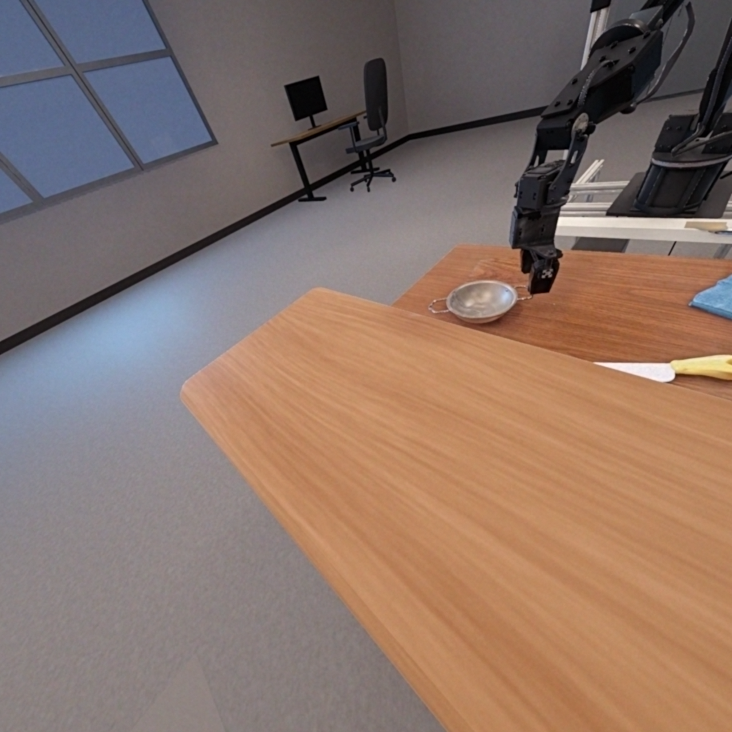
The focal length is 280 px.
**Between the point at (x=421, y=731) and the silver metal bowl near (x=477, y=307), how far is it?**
That's roughly 823 mm.

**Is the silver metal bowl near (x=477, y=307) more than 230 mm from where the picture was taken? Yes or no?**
yes

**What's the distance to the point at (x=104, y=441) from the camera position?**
I'd estimate 1399 mm.

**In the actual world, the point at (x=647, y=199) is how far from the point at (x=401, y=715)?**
Looks like 1096 mm.

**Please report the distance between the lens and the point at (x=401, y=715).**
That's 563 mm.

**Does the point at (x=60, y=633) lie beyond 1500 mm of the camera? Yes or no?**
no

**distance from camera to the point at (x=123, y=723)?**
Around 657 mm.

